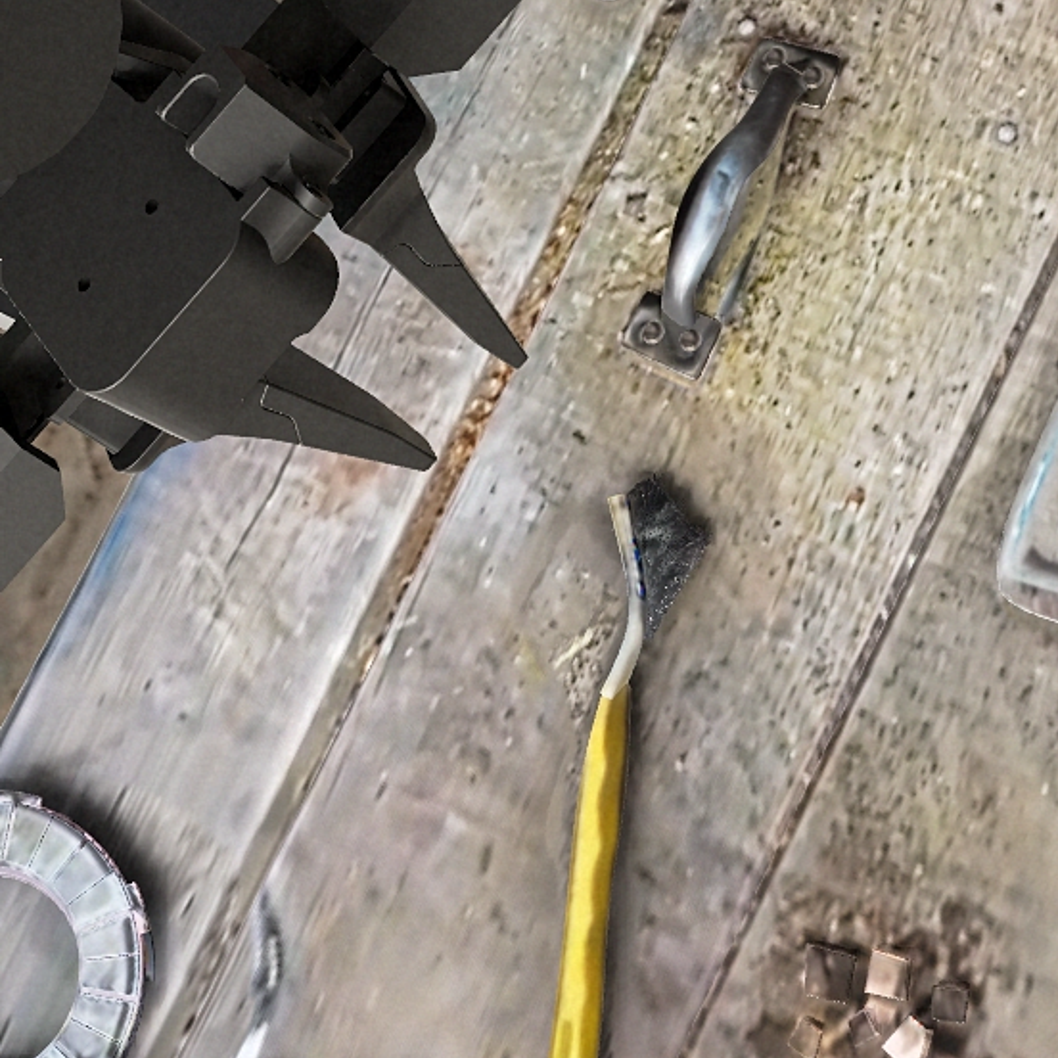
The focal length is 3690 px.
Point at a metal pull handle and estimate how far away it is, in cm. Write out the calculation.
Position in the image: (685, 347)
Opposite edges: (656, 363), (801, 46)
Size in the image = sqrt((801 - 656)^2 + (363 - 46)^2) = 349 px
Actual size: about 9.8 cm
Distance from the camera = focal length * actual size / size in the image = 3690 * 9.8 / 349 = 103.6 cm
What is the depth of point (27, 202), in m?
0.72
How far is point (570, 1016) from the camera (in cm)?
97.6
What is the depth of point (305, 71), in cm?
76.1
